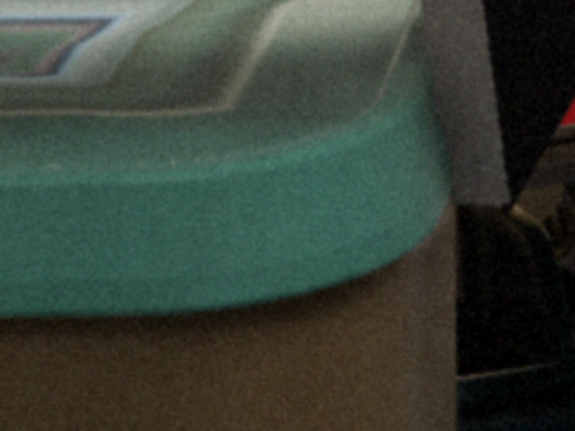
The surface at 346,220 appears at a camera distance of 43.6 centimetres.
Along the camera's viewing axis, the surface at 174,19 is 48.7 centimetres out.
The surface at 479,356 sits 69.8 centimetres from the camera.
